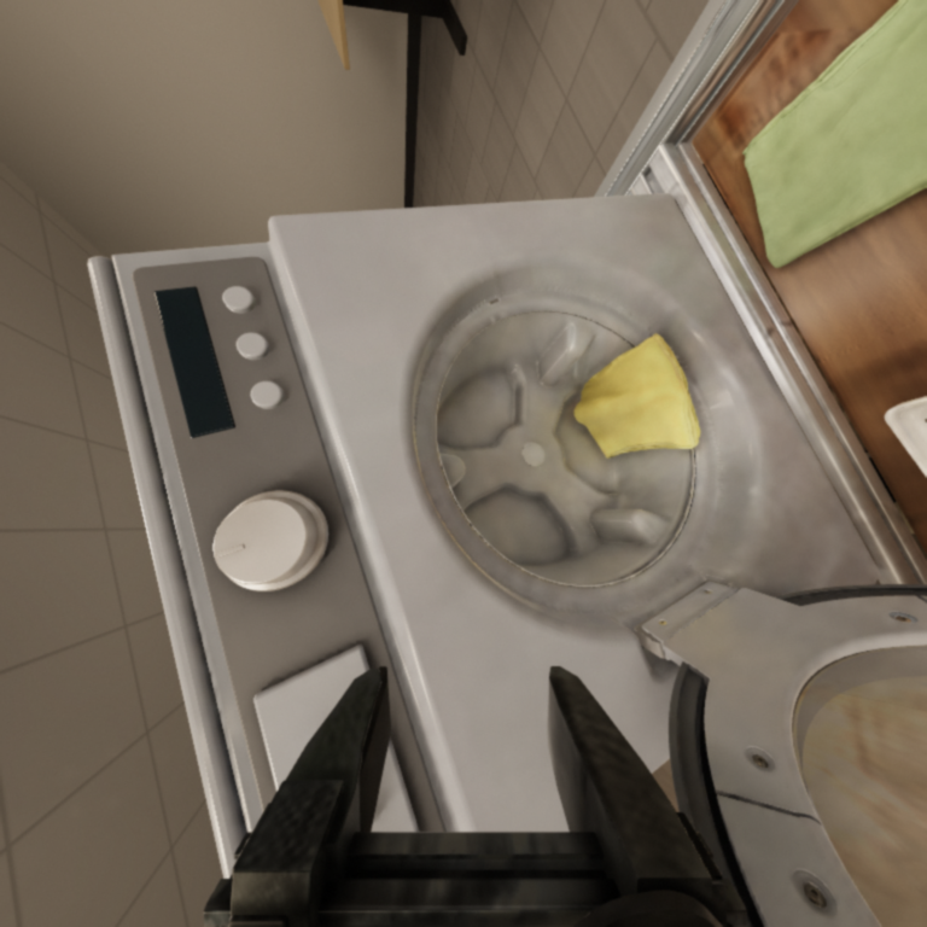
side offset from the jaws to the yellow cloth at pixel x=662, y=404 - 7 inches right
the spot at x=695, y=618 side relative to gripper (left/right) - Right
lateral correction for the washing machine dial at pixel x=248, y=552 - Left
